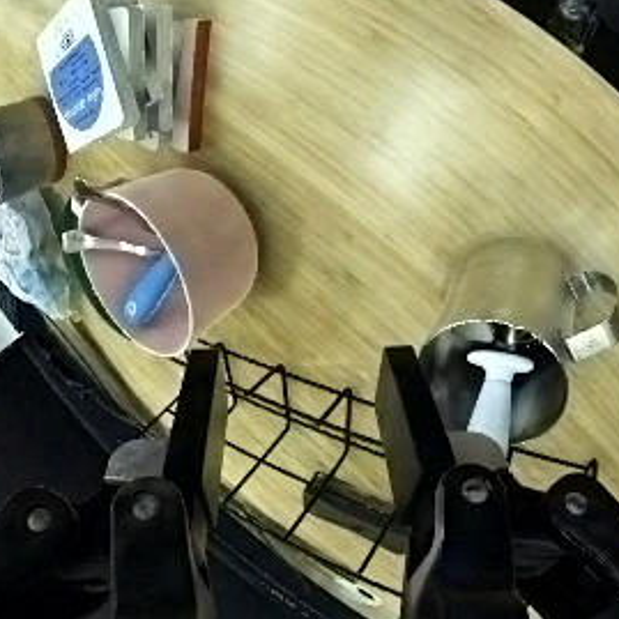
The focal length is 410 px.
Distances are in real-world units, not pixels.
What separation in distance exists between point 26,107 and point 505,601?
518mm

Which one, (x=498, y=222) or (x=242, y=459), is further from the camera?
(x=242, y=459)

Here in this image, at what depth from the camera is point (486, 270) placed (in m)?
0.181

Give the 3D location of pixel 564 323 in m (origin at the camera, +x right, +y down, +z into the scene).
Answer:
(0.112, 0.007, 0.158)

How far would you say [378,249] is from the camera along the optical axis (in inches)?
10.02

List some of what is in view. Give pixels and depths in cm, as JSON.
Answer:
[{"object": "metal pot", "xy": [17, 148], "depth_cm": 32.9}, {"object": "plastic bag", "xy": [33, 272], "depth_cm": 45.2}]

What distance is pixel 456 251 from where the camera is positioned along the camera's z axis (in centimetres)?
22.7

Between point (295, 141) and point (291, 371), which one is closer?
point (295, 141)

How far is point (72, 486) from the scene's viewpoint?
0.515m

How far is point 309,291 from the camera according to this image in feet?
0.991

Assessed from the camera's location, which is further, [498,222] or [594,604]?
[498,222]

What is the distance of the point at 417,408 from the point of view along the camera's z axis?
0.261ft

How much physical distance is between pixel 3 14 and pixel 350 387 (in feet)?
2.052

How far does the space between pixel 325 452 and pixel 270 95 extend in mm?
324

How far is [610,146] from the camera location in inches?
6.00

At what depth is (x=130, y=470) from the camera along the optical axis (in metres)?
0.066

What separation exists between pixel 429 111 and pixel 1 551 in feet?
0.771

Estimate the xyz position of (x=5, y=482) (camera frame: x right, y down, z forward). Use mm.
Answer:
(-461, 275, 475)
